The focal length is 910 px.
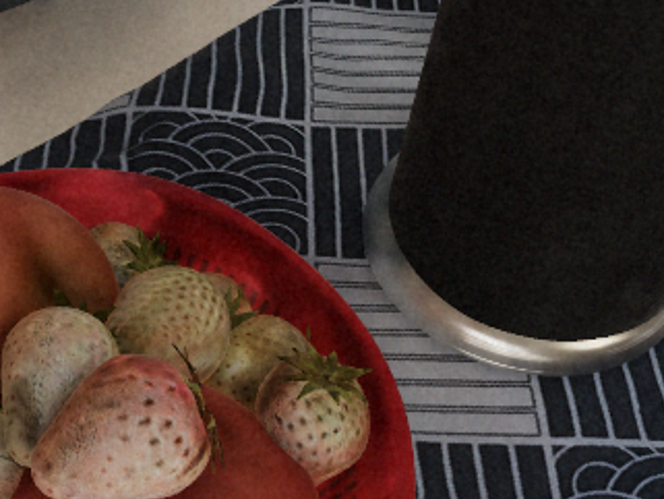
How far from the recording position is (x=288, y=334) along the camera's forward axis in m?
0.252

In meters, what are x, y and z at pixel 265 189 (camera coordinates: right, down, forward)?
(-0.028, -0.024, 0.375)

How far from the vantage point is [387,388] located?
0.243 meters

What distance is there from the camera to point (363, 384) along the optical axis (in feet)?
0.806

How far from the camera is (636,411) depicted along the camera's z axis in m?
0.330

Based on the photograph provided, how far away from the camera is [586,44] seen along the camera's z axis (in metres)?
0.244

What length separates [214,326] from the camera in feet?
0.759

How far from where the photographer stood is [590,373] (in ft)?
1.108

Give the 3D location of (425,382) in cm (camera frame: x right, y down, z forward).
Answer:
(3.2, 4.7, 32.6)

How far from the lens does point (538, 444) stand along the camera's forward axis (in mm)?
316

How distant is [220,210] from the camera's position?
0.280 meters
